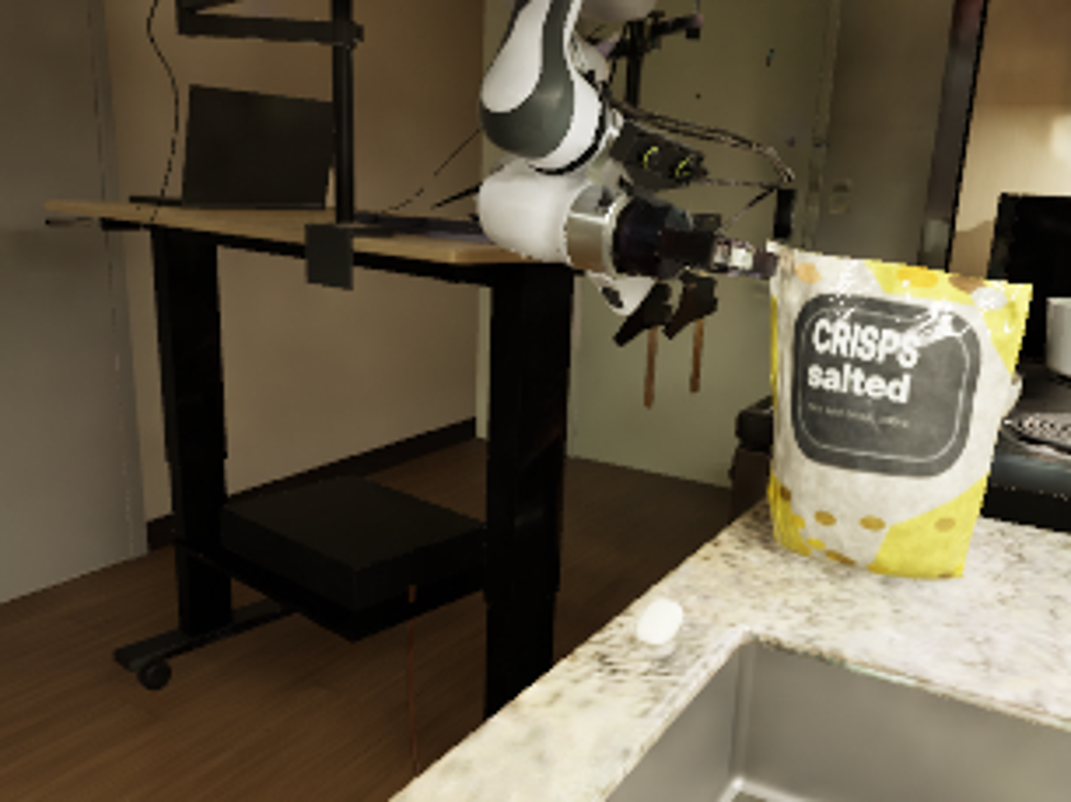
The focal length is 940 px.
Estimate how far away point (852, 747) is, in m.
0.699
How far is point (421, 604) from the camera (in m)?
1.844
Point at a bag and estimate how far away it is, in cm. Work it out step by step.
Pixel: (852, 432)
Edges: (850, 567), (899, 266)
Apparent span = sqrt((899 - 850)**2 + (567 - 266)**2) = 305 px
True span ~ 26.1 cm
Depth = focal length * true span / apparent span = 940 * 26.1 / 305 = 80.4 cm
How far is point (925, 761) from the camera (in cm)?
67.4
